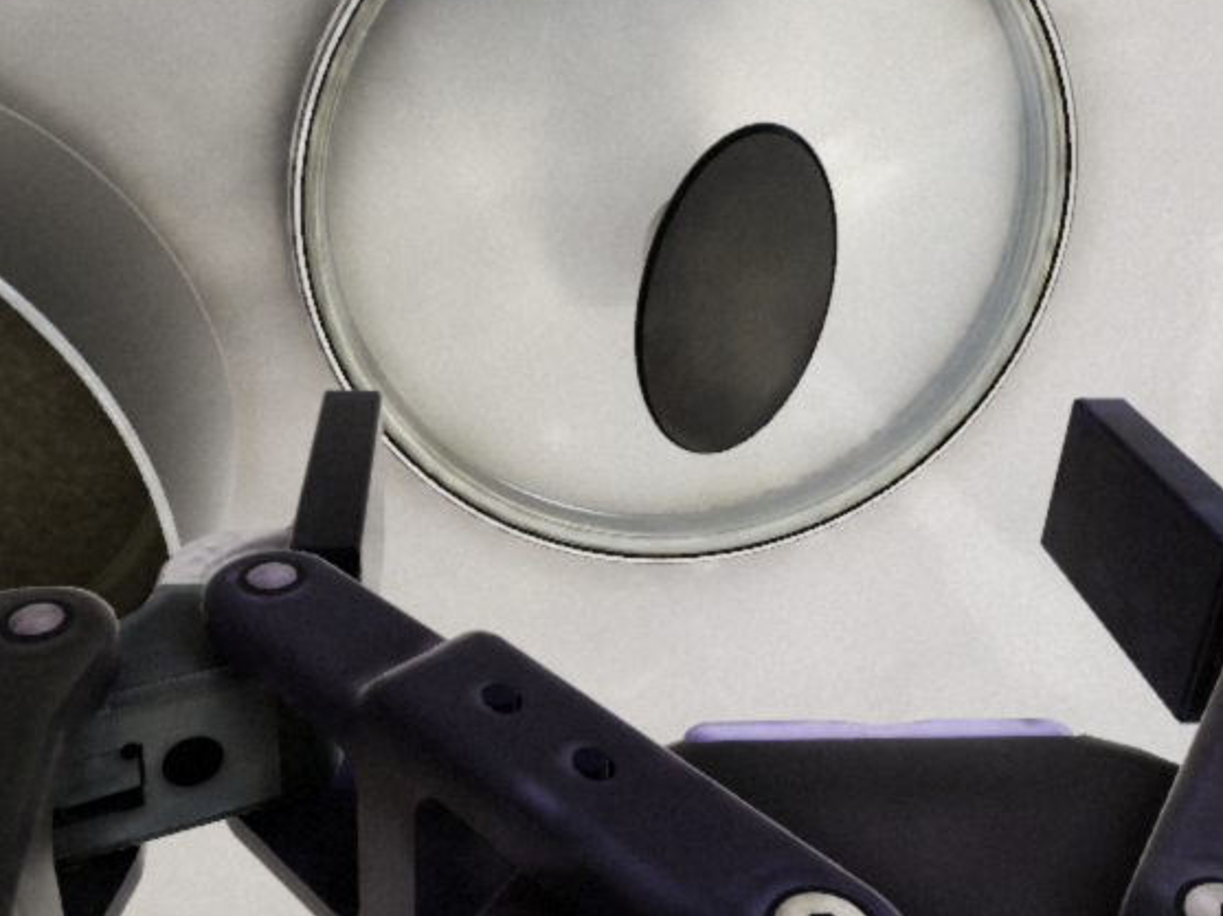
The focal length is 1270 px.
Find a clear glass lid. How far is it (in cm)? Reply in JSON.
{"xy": [624, 58], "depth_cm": 24.5}
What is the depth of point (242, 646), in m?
0.104
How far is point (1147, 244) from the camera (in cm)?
29.9
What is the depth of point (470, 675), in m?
0.092
